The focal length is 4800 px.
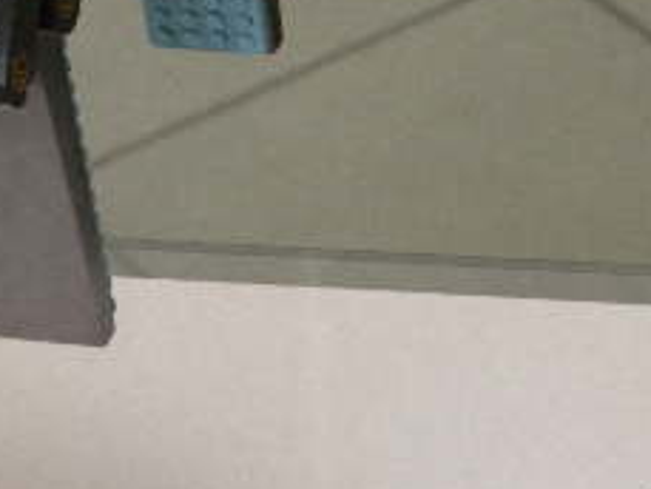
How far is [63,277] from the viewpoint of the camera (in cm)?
77.1

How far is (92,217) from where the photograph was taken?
2.519ft

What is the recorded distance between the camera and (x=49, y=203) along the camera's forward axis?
76.1 centimetres

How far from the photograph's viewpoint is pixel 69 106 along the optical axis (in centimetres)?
75.5

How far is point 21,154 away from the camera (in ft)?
2.48

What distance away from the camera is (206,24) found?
84.2 centimetres
